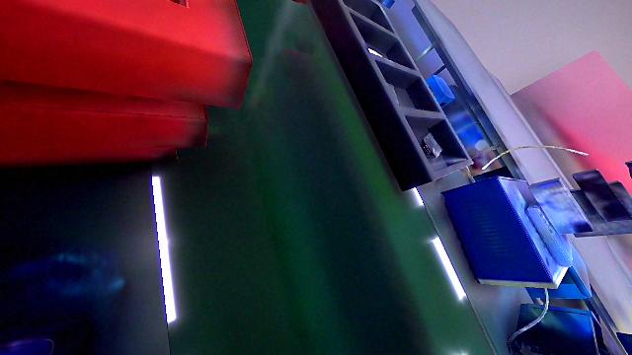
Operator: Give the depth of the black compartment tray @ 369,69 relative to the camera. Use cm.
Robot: 32.9 cm
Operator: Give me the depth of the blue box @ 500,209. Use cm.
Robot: 31.2 cm
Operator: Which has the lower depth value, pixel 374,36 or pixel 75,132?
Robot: pixel 75,132
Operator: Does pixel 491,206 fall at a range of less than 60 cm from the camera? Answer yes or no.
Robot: yes
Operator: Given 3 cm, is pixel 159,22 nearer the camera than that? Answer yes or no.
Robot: no
